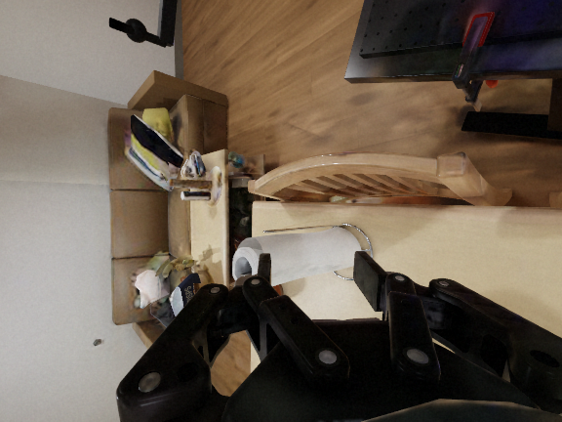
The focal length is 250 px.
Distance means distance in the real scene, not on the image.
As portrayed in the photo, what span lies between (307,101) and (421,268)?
4.537 feet

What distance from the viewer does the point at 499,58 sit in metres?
0.349

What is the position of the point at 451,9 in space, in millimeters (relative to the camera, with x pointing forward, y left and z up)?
(371, -255, 302)

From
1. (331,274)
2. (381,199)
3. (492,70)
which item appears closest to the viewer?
(492,70)

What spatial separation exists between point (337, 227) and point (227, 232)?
3.681ft

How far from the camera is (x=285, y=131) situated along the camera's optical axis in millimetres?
1720

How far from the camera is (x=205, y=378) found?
0.068 m

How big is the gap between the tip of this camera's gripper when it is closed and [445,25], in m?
0.441

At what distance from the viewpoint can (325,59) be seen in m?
1.469

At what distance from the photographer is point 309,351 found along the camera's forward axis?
71mm

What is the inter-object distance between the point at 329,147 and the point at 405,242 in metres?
1.084

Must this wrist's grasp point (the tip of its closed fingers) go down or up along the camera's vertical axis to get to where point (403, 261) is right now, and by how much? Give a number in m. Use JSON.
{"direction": "down", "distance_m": 0.061}

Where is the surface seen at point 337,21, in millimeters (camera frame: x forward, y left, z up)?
(1406, -319, 1083)

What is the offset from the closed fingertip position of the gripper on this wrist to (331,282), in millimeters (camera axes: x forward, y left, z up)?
(421, -100, -137)

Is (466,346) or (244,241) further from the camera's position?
(244,241)

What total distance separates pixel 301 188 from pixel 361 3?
103.8 cm

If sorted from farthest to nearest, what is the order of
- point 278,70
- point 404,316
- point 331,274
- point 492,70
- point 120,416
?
point 278,70
point 331,274
point 492,70
point 404,316
point 120,416

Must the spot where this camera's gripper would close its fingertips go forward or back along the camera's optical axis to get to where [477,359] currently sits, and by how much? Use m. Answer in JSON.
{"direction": "back", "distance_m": 0.072}

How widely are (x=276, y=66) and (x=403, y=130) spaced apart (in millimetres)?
1082

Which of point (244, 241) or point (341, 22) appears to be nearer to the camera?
point (244, 241)

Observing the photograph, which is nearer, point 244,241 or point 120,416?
point 120,416

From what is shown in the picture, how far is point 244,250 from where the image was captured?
1.197 feet

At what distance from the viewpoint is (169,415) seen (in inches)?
2.52

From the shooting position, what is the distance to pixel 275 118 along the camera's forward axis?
5.869 feet

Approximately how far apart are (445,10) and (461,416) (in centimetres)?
52.7

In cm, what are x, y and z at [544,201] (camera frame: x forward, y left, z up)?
(84.3, -89.5, 3.2)

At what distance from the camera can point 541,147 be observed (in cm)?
84.5
